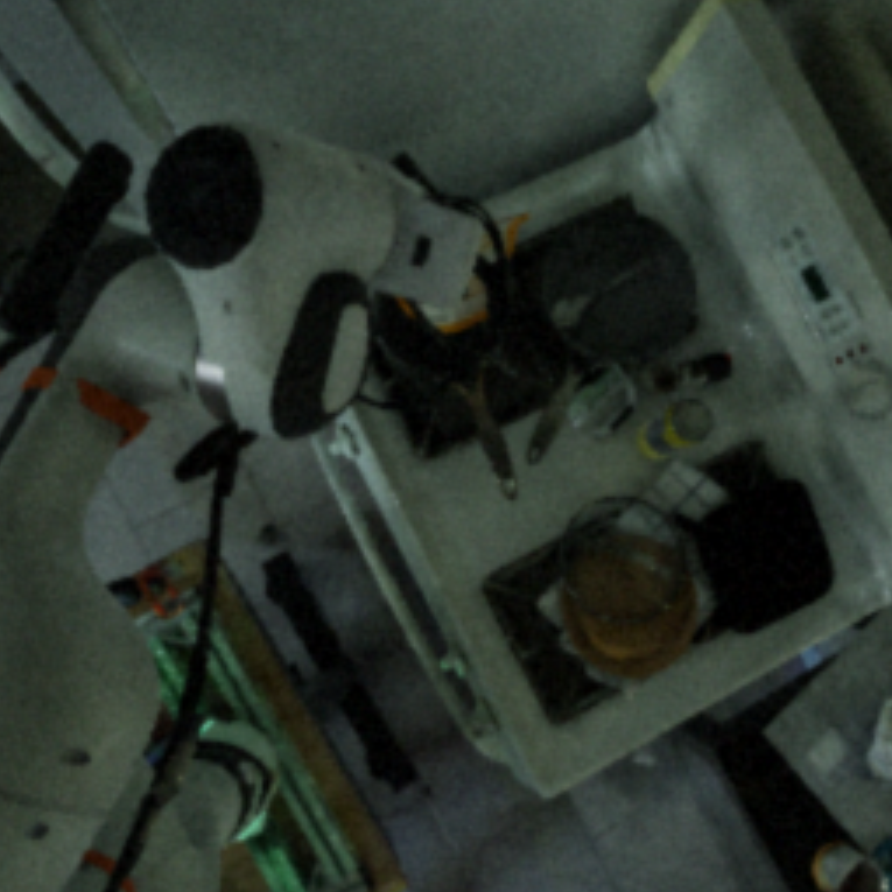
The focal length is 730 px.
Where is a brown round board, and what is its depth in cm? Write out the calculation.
Position in the image: (631, 659)
Edge pixels: (567, 636), (698, 617)
Size in the image = sqrt((698 - 567)^2 + (636 - 617)^2) = 132 px
Actual size: about 17.5 cm
Depth = focal length * actual size / size in the image = 730 * 17.5 / 132 = 96.8 cm
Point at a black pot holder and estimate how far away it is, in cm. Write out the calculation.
Position in the image: (750, 564)
Edge pixels: (738, 497), (782, 618)
Size in the image = sqrt((782 - 738)^2 + (618 - 497)^2) = 129 px
Actual size: about 17.4 cm
Depth = focal length * actual size / size in the image = 730 * 17.4 / 129 = 98.5 cm
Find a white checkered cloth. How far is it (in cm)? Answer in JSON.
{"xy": [683, 484], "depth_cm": 97.7}
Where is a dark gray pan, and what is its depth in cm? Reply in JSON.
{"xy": [599, 334], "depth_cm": 97.7}
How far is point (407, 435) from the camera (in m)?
0.97
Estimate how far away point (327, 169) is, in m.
0.40
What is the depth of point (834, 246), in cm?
80.2
